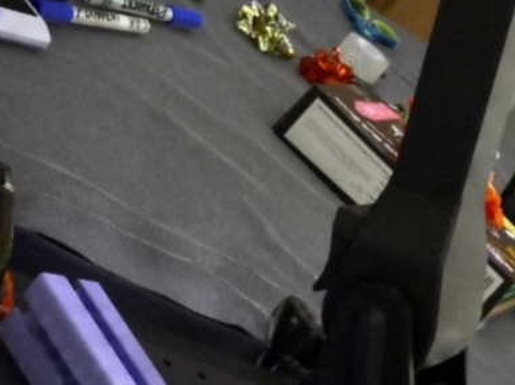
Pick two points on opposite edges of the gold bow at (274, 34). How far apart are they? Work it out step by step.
True size ≈ 7.0 cm
Opposite edges: (245, 4), (294, 54)
Size in pixels = √((294 - 245)² + (54 - 4)²) = 70 px
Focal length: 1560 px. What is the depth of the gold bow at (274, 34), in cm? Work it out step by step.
Distance = focal length × true size / size in pixels = 1560 × 7.0 / 70 = 156.0 cm
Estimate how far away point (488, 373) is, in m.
1.257
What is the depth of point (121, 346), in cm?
74.5
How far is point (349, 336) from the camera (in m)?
0.706
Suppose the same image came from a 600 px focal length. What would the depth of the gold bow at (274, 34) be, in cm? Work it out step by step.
Distance = focal length × true size / size in pixels = 600 × 7.0 / 70 = 60.0 cm
